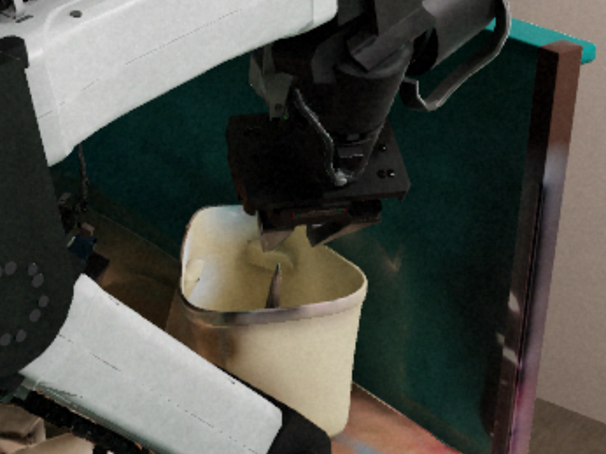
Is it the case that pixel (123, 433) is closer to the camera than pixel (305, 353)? Yep.
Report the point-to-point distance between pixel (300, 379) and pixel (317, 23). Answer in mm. ~367 mm.
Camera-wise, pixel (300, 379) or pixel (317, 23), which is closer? Pixel (317, 23).
